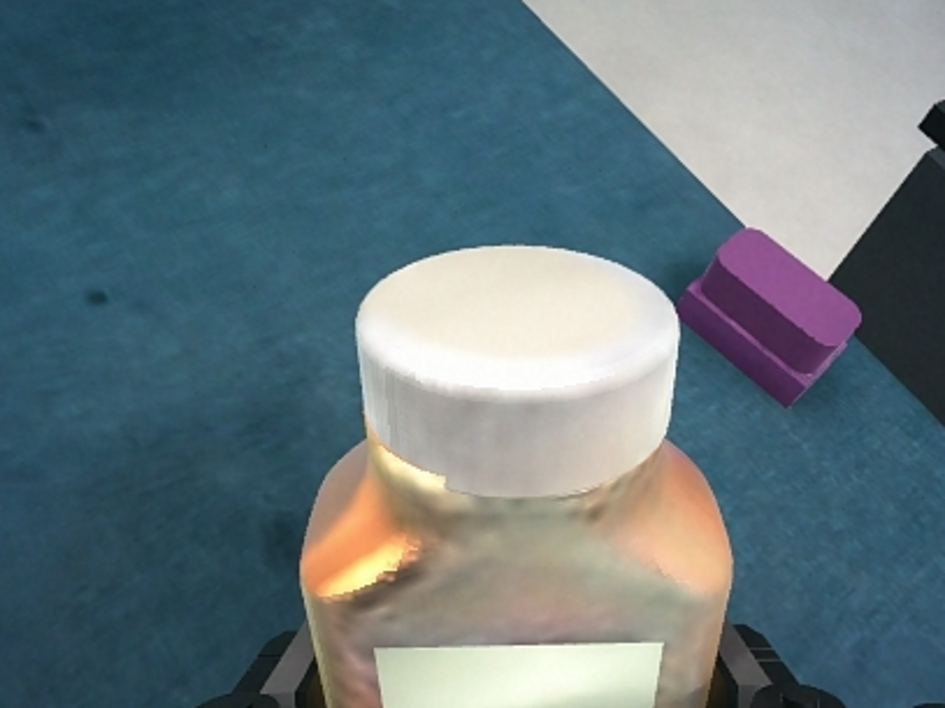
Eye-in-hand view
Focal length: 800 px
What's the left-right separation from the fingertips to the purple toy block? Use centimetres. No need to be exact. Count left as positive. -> -10
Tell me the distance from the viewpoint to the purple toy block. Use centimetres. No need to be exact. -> 31
